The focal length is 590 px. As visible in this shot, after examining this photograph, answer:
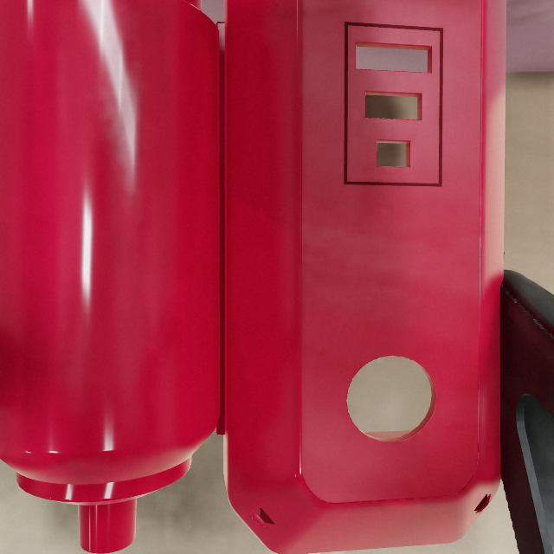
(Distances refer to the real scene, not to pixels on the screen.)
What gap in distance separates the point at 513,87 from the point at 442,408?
0.379 feet

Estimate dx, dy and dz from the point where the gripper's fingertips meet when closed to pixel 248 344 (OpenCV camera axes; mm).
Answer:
(1, 4, -15)

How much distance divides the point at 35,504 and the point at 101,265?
129 millimetres

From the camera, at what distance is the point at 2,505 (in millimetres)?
169

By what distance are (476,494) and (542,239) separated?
10.0cm

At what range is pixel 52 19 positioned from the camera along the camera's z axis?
0.068 m

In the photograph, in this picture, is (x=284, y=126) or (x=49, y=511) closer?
(x=284, y=126)

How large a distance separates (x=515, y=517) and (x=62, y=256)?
7.0 cm

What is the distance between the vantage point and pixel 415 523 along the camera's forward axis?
79 millimetres

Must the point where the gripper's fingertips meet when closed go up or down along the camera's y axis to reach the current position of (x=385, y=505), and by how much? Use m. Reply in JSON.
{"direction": "down", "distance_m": 0.025}

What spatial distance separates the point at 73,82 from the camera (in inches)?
2.68

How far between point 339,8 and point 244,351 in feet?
0.148

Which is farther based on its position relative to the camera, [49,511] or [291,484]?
[49,511]

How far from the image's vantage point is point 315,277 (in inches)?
2.85

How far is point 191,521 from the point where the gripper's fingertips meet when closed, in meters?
0.100

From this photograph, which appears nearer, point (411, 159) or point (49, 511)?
point (411, 159)

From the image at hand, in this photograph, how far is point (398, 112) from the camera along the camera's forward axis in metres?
0.160

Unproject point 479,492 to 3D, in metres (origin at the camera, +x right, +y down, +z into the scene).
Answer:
(0.028, 0.029, 0.080)

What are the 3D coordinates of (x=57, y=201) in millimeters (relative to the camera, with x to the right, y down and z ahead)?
(-26, -9, 68)

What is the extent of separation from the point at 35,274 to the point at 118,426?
0.067 feet

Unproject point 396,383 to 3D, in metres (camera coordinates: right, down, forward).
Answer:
(0.033, 0.029, 0.163)

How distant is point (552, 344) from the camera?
0.069m

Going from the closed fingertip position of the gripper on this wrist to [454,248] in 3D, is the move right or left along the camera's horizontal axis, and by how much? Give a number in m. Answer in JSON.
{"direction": "right", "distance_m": 0.028}

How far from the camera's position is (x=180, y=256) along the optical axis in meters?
0.075

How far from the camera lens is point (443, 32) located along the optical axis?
0.074 meters
